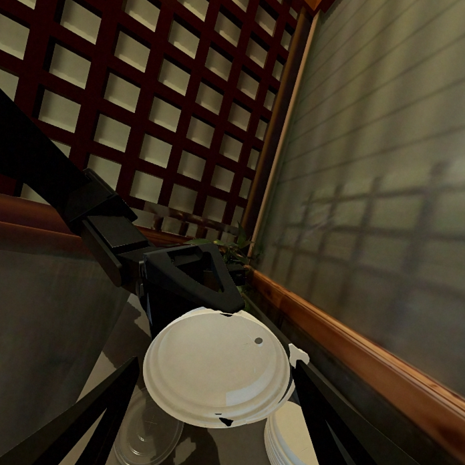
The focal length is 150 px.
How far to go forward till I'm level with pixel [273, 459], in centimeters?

6.0 centimeters

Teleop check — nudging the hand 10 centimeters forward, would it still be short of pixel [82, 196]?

yes

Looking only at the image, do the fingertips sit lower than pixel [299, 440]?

no

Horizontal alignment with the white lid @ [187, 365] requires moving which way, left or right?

left

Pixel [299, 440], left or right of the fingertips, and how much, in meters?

right 0.112 meters

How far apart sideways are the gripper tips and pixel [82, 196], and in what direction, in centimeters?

left 27.4 centimeters

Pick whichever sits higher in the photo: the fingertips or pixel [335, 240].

pixel [335, 240]

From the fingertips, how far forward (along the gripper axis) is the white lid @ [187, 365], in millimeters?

13 millimeters

